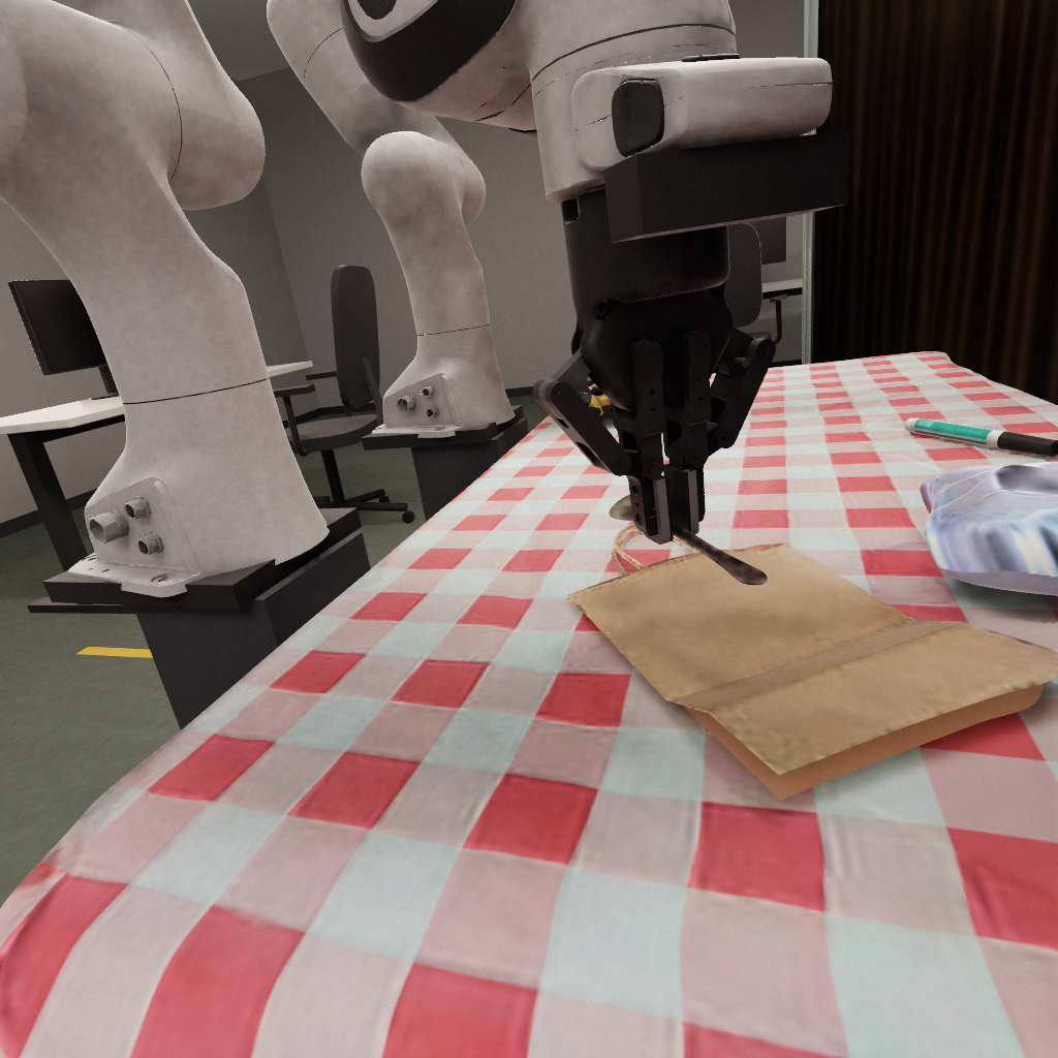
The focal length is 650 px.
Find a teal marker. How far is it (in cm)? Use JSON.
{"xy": [956, 431], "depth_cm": 61.8}
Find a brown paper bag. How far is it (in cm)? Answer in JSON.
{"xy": [815, 702], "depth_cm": 26.9}
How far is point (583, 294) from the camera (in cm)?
30.2
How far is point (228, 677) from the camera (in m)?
0.543
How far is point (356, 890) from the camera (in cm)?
23.2
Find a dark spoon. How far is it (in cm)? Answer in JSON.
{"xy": [736, 569], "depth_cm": 30.6}
